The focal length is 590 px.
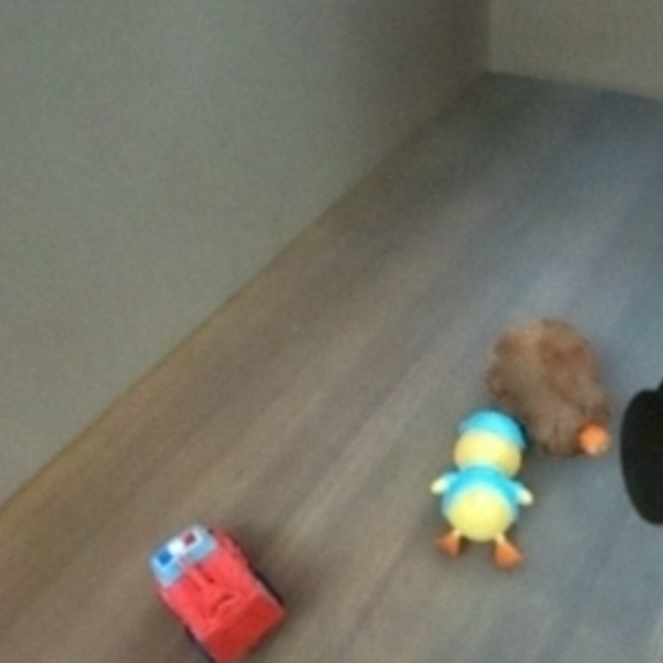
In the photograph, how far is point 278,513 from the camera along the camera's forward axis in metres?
0.476

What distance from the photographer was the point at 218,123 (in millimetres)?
623

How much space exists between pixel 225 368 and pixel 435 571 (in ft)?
1.000

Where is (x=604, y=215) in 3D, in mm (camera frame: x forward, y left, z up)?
(671, -324, 131)

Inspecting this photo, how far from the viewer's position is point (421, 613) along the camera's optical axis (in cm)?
38.8

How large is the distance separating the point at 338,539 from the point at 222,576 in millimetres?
104

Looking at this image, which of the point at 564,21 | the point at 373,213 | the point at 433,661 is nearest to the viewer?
the point at 433,661

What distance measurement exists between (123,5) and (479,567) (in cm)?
50.6

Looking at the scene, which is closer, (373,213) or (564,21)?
(373,213)

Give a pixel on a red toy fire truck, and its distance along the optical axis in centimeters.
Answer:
(227,615), 35.5 centimeters

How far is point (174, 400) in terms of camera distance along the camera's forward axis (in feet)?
1.955

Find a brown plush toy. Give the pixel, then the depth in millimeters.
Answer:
[534,389], 435 millimeters

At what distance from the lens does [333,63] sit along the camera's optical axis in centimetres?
72.0

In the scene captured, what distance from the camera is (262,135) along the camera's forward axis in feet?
2.194

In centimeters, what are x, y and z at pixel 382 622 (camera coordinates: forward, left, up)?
(39.1, -3.7, -21.0)

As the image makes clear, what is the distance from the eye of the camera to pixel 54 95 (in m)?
0.504

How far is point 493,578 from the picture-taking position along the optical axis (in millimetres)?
394

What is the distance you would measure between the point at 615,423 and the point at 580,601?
164 mm
